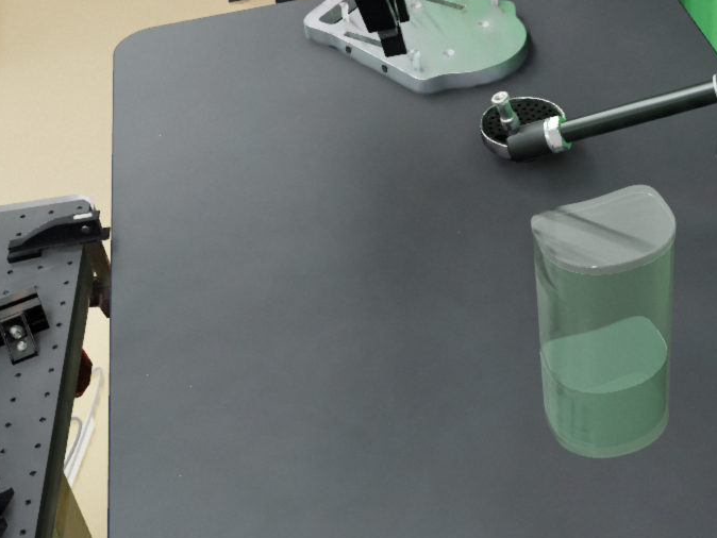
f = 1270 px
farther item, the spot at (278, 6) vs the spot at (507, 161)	the spot at (278, 6)
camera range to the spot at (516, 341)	1125mm
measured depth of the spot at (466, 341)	1134mm
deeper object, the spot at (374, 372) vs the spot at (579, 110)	the spot at (579, 110)
